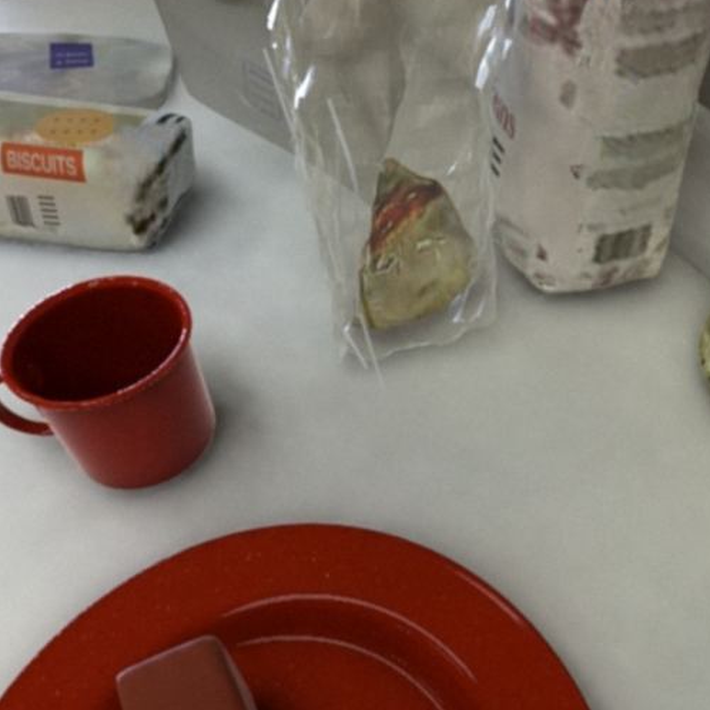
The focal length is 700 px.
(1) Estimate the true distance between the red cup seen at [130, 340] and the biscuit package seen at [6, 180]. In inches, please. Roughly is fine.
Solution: 8 inches
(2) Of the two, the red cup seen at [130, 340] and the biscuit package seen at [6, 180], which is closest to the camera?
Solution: the red cup
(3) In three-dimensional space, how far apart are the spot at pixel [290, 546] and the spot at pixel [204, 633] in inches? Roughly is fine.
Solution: 2 inches
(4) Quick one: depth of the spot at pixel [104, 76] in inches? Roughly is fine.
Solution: 27 inches
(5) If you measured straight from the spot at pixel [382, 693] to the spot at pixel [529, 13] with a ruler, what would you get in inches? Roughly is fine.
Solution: 13 inches
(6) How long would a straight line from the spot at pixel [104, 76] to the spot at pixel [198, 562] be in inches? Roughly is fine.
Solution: 21 inches
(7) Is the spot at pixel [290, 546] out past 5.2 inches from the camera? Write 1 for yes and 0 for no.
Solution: 1
